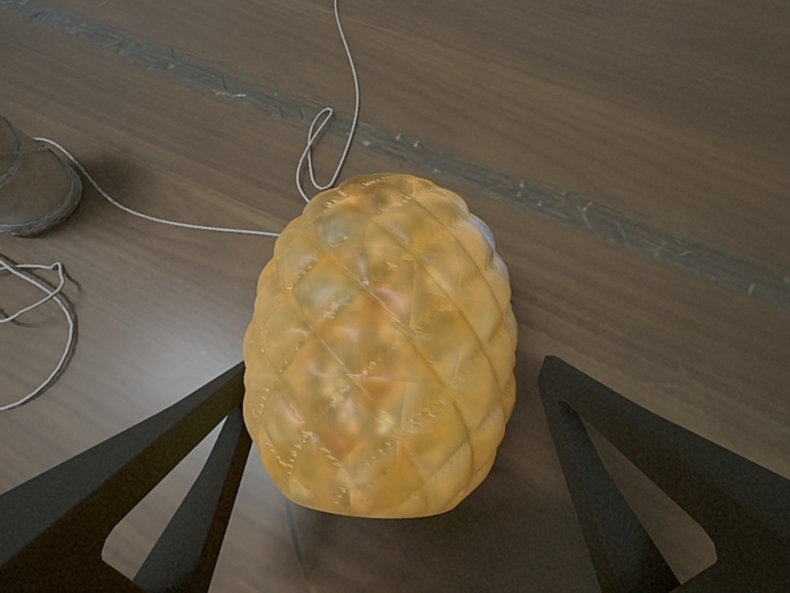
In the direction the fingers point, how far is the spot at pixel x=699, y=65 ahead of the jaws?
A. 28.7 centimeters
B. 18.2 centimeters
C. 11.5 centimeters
B

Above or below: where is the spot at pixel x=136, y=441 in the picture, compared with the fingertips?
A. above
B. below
B

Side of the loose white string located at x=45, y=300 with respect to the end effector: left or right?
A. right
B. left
B

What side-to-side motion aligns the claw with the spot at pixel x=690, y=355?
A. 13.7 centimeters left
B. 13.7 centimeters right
B

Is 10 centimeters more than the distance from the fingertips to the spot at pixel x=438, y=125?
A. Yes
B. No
B

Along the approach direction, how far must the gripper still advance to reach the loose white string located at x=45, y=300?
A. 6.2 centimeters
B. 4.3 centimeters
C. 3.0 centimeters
B

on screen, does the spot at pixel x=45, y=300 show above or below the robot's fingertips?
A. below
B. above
B

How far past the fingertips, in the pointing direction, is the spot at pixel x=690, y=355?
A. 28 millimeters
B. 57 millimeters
A

